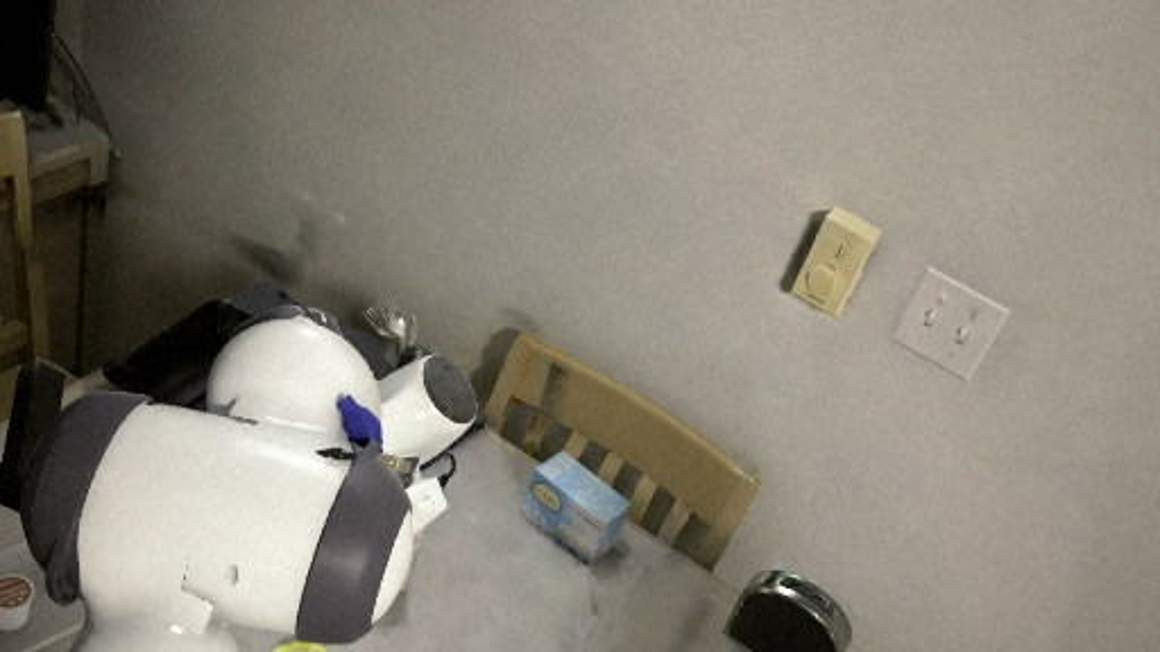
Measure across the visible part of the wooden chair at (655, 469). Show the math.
True size ≈ 41.8 cm
Edge pixels: (500, 370), (740, 524)
Size in the image = √((740 - 500)² + (524 - 370)²) = 285 px
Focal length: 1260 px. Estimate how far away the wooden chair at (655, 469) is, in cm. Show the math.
Distance from the camera = focal length × true size / size in the image = 1260 × 41.8 / 285 = 184.8 cm
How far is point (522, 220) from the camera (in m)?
1.860
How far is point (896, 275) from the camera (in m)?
1.589
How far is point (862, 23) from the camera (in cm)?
148.1
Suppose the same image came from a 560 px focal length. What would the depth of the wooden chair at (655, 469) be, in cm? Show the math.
Distance from the camera = focal length × true size / size in the image = 560 × 41.8 / 285 = 82.1 cm
